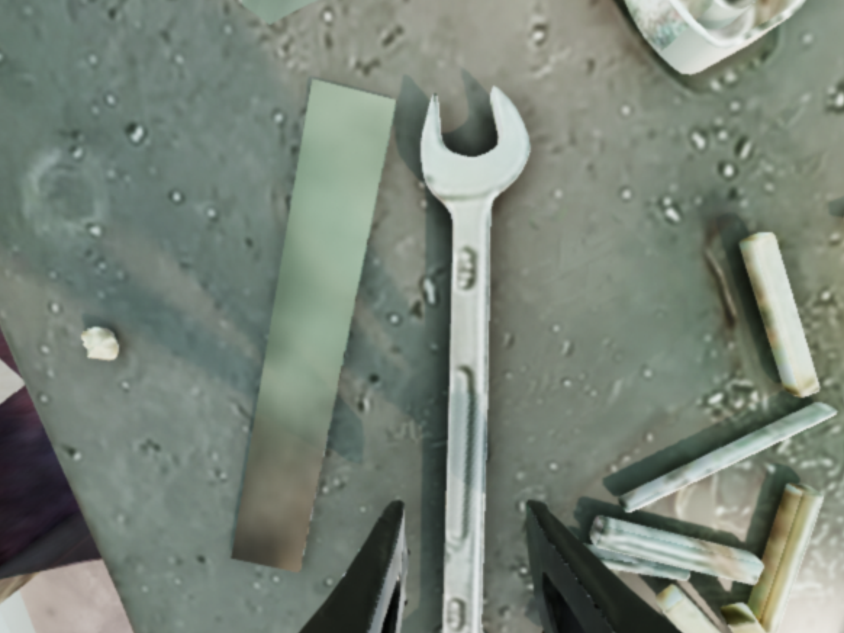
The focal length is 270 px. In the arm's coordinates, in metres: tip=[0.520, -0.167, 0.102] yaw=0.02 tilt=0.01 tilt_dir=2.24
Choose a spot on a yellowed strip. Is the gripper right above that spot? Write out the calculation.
Yellowed strip: at (780, 584)
Where the gripper would land: (463, 508)
Error right in the picture ≈ 0.100 m
Error up in the picture ≈ -0.028 m
Picture right, in the arm's axes = (cos(yaw), sin(yaw)) = (cos(0.02), sin(0.02)) = (1.000, 0.020)
Picture up, in the arm's axes = (-sin(yaw), cos(yaw)) = (-0.020, 1.000)
Move = error right × picture right + error up × picture up = 0.100 × (1.000, 0.020) + (-0.028) × (-0.020, 1.000) = (0.101, -0.026) m
Target = tip + move = (0.520, -0.167) + (0.101, -0.026) = (0.621, -0.193) m
Length of the move = √(0.101² + (-0.026)²) = 0.104 m
Lined up (within 0.02 m)? 0.104 ≥ 0.02, so no
